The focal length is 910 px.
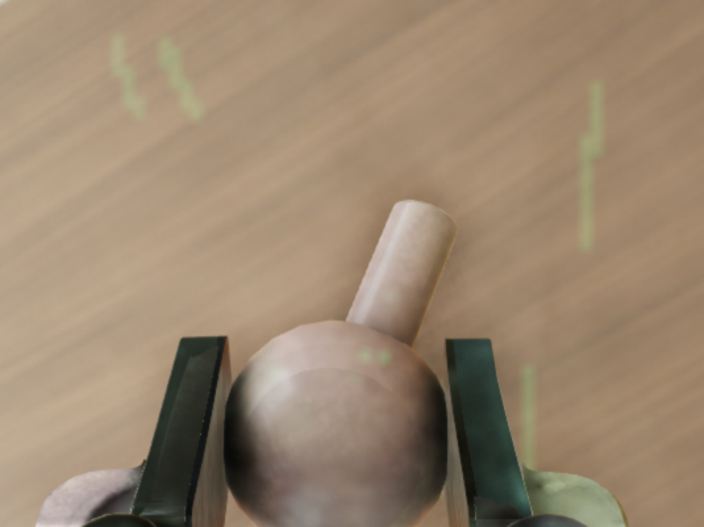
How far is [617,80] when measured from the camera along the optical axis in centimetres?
17.2

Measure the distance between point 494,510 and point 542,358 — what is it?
7.2 centimetres

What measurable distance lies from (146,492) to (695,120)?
122 mm

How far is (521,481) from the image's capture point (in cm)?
11.1

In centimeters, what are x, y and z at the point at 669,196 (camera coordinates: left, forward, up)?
(-6.0, 17.2, 1.3)

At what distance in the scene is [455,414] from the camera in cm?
12.1

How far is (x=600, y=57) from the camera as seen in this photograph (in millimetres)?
173

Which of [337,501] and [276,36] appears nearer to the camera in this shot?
[337,501]

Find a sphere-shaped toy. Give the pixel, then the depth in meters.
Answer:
(342, 492), 0.122 meters

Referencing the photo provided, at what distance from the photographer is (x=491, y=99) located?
0.573 feet

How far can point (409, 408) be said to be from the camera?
0.415 ft

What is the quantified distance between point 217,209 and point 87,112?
33 millimetres

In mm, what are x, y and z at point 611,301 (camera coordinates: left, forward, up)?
(-49, 174, -7)

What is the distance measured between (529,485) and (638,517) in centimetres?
7.2

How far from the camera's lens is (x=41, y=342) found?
7.25 inches

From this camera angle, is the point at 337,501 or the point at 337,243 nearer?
the point at 337,501

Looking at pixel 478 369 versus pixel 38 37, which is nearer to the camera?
pixel 478 369

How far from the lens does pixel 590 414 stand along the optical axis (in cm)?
17.5
